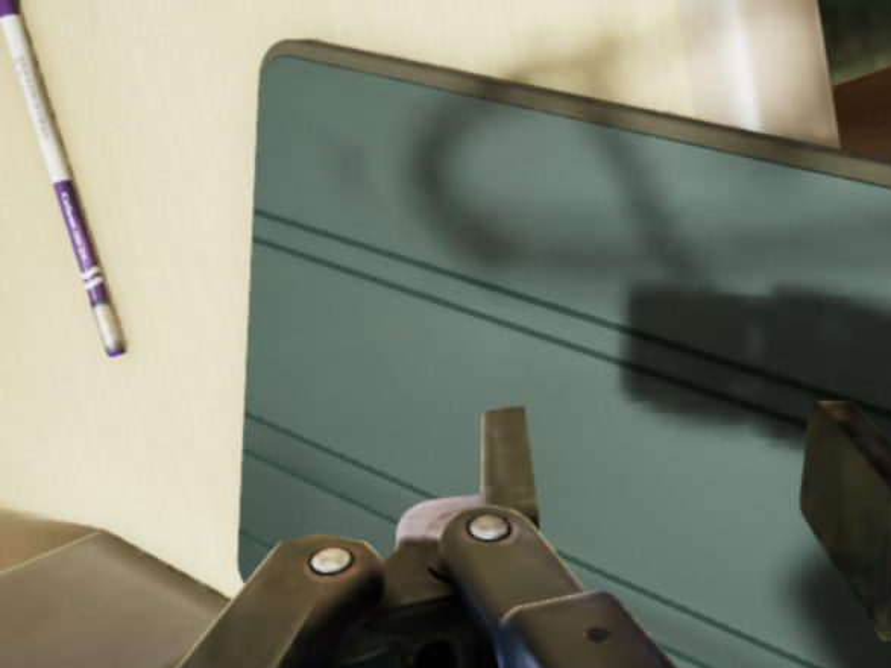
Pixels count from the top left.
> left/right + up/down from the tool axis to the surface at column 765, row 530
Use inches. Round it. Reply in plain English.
The alignment correction needed for the surface at column 765, row 530 in the gripper's own frame is 2 in to the right and 2 in down.
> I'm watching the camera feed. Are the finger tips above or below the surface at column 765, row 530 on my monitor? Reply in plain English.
In the photo, the finger tips are above the surface at column 765, row 530.
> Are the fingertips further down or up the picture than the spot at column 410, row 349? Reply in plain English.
In the picture, the fingertips appear further down.
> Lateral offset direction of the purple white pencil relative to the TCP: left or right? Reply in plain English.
To grasp the purple white pencil, the jaws have to slide left.
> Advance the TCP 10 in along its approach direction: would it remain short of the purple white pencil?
No
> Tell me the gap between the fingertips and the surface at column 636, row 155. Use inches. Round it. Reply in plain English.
The separation between the fingertips and the surface at column 636, row 155 measures 4 in.
